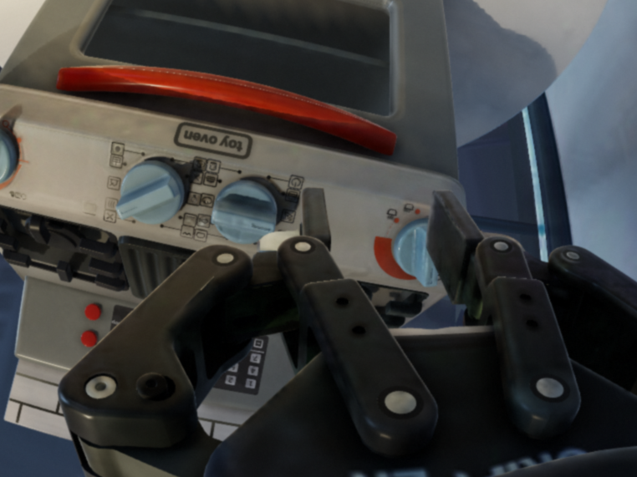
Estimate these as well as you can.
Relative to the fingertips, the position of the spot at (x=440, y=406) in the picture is lower.
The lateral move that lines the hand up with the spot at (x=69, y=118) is 0.171 metres left.
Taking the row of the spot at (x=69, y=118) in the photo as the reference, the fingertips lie below it.
